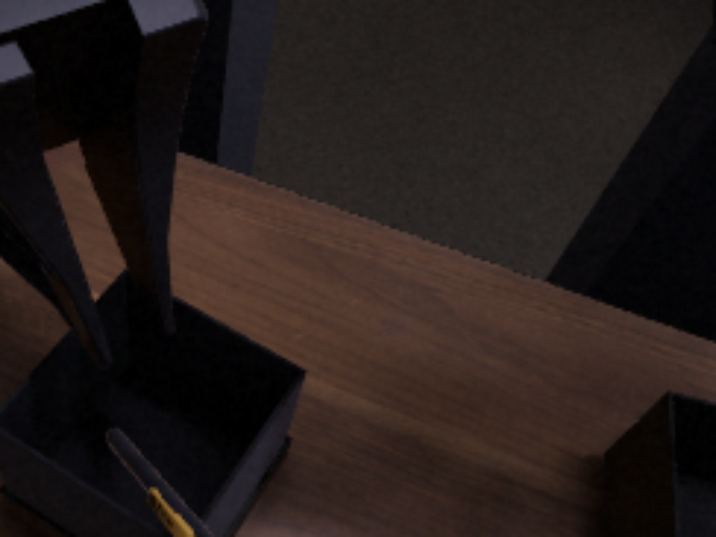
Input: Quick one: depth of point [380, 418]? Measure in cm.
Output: 40.1
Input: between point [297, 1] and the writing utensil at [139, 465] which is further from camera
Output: point [297, 1]
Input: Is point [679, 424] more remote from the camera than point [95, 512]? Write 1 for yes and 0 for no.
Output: 1
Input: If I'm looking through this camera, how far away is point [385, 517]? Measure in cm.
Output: 37.2
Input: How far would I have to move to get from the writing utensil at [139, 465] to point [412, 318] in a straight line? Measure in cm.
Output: 17.9
